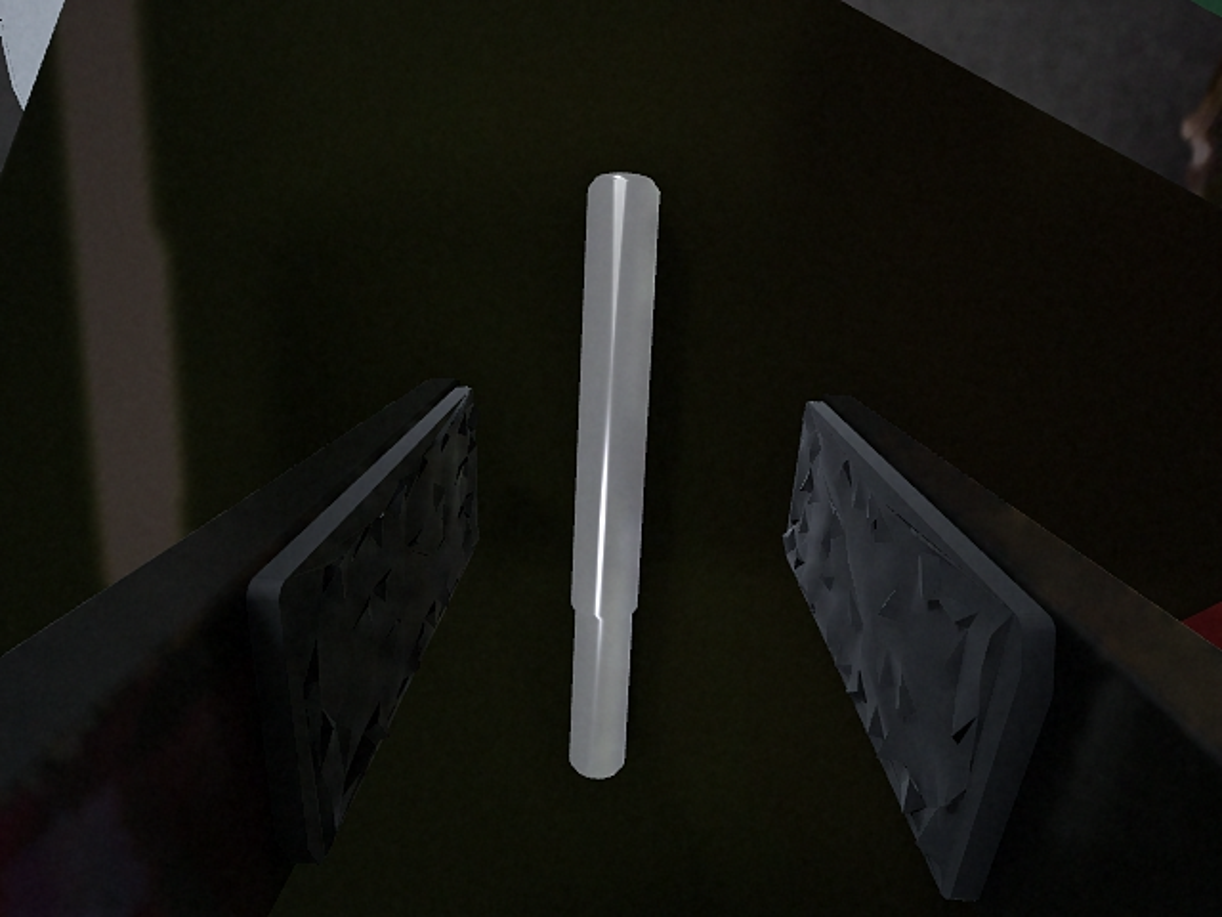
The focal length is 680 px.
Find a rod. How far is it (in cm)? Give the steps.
Location: (611, 258)
Edge pixels: (599, 777), (624, 173)
Span in pixels = √((624 − 599)² + (777 − 173)²) = 605 px
Actual span ≈ 8.3 cm
Distance = focal length × actual span / span in pixels = 680 × 8.3 / 605 = 9.3 cm
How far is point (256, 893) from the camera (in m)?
0.04
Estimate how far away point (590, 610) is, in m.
0.09
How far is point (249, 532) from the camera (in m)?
0.04
